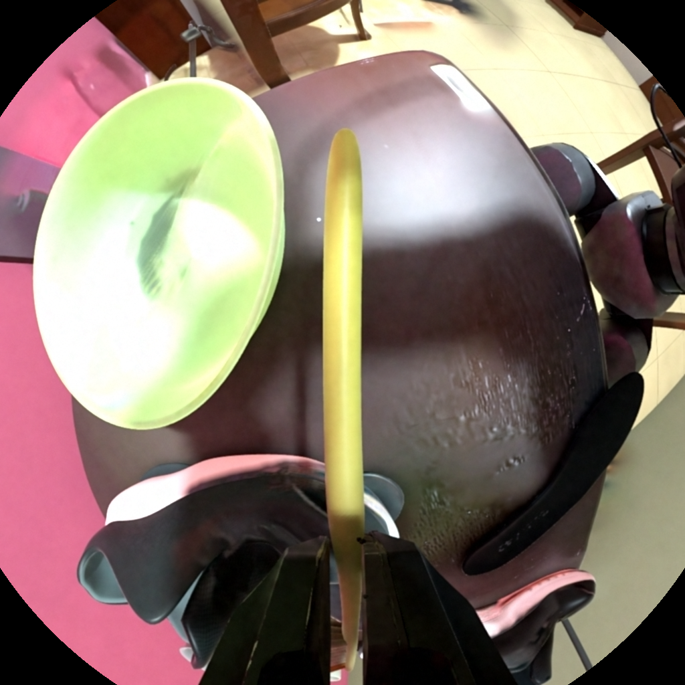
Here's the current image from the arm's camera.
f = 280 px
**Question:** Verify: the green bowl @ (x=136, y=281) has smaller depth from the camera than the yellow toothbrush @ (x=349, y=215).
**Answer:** No

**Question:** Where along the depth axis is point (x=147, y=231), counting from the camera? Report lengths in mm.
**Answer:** 180

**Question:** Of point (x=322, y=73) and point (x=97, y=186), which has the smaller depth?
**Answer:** point (x=97, y=186)

